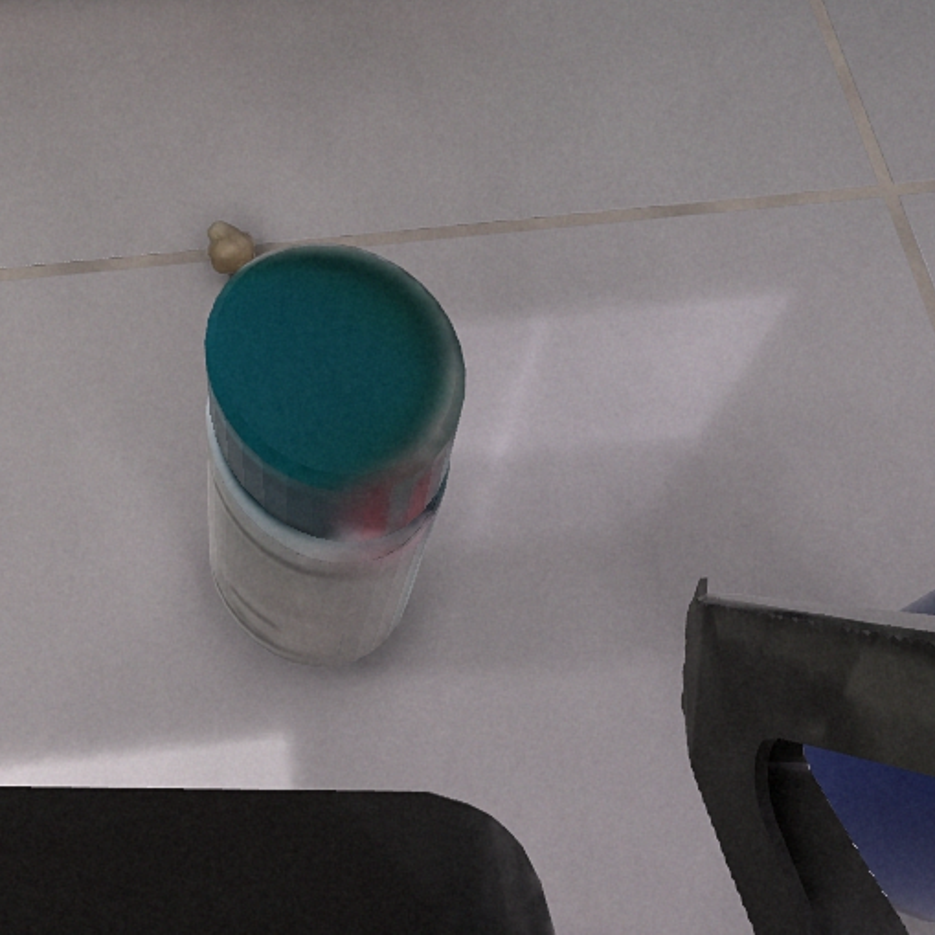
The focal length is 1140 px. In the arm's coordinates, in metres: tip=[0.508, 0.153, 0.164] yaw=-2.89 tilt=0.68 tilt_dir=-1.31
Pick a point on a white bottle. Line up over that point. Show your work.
White bottle: at (324, 632)
Spot straight below the gripper: (316, 796)
Gap right in the picture ≈ 0.002 m
Gap up in the picture ≈ 0.024 m
Picture right, in the arm's axes = (cos(yaw), sin(yaw)) = (cos(-2.89), sin(-2.89)) = (-0.969, -0.249)
Picture up, in the arm's axes = (-sin(yaw), cos(yaw)) = (0.249, -0.969)
Move = gap right * picture right + gap up * picture up = 0.002 * (-0.969, -0.249) + 0.024 * (0.249, -0.969) = (0.004, -0.024) m
Goal = tip + move = (0.508, 0.153) + (0.004, -0.024) = (0.512, 0.129) m
Length of the move = sqrt(0.004^2 + (-0.024)^2) = 0.024 m
Lined up before moving (within 0.02 m)? 0.024 >= 0.02, so no
